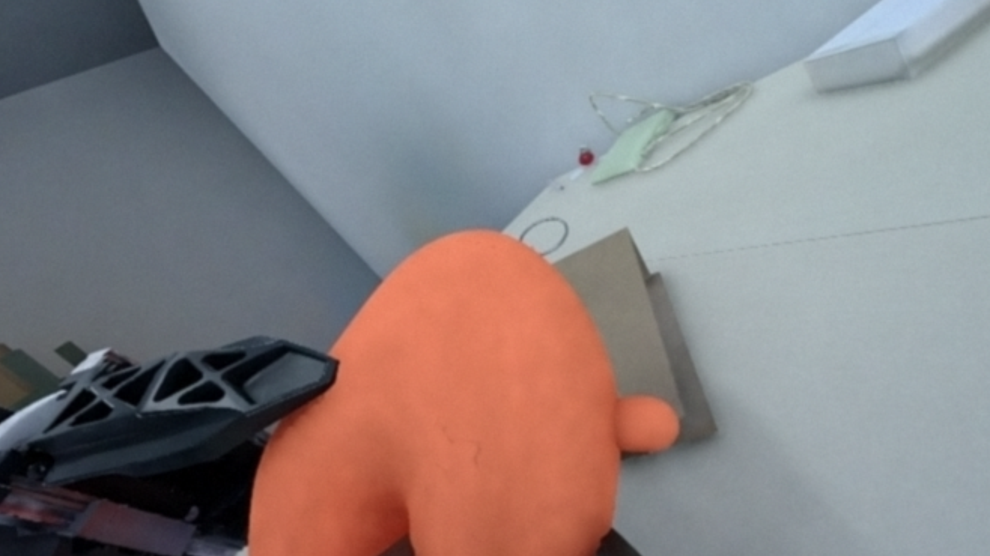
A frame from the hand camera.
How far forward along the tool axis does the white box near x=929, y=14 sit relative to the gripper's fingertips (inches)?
Still 8.7 in.
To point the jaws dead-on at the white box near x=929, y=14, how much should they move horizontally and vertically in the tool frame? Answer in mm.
Shift 311 mm to the right and 214 mm up.
